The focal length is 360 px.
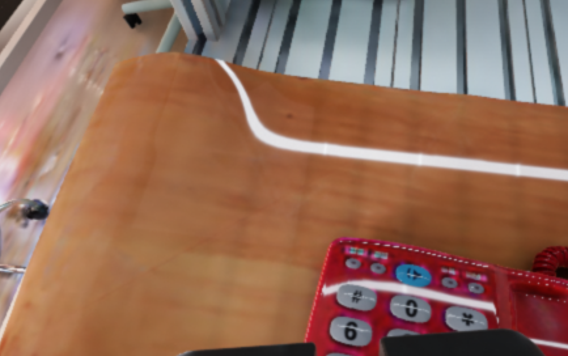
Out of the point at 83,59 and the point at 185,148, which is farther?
the point at 83,59

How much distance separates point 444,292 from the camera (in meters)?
0.192

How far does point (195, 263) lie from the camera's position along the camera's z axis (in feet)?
0.846

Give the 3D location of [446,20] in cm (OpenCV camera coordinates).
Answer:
(15.5, -14.9, 32.6)

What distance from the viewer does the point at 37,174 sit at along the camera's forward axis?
4.052 ft

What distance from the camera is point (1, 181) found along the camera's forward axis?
4.072 ft

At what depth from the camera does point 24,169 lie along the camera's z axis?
1.250 m

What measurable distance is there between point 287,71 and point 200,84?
0.075m

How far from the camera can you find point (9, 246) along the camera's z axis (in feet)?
3.736

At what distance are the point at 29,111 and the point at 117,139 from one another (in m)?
1.279

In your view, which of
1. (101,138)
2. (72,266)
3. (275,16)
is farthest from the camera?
(275,16)

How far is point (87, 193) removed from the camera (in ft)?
0.978

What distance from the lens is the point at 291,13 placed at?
36.5cm

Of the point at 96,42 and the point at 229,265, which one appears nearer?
the point at 229,265

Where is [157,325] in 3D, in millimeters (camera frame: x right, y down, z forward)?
(-81, 97, 244)

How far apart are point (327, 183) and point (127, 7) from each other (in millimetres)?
1405

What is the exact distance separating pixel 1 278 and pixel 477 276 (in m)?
1.290
